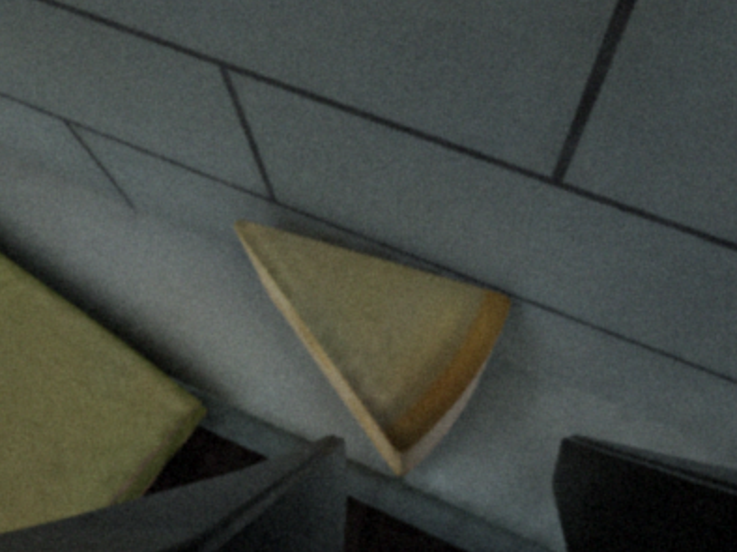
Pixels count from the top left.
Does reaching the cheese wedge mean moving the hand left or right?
left
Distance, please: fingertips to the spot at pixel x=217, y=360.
approximately 7.3 centimetres
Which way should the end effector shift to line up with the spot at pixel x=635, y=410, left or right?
right
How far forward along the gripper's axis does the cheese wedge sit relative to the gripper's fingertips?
approximately 2.6 centimetres
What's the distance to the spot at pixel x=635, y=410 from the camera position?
approximately 14.4 centimetres
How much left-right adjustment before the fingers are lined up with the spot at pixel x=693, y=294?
right: 3.5 centimetres
